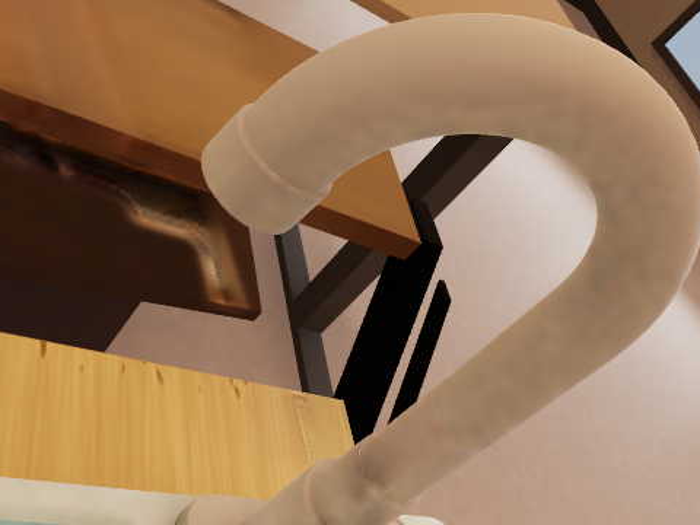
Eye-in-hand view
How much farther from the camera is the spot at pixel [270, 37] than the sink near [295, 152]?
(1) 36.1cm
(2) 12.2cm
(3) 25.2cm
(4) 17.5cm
1
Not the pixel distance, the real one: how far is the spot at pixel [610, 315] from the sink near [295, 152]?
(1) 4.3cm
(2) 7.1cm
2
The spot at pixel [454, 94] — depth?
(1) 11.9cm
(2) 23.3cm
1
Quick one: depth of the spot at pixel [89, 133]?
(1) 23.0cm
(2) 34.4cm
2
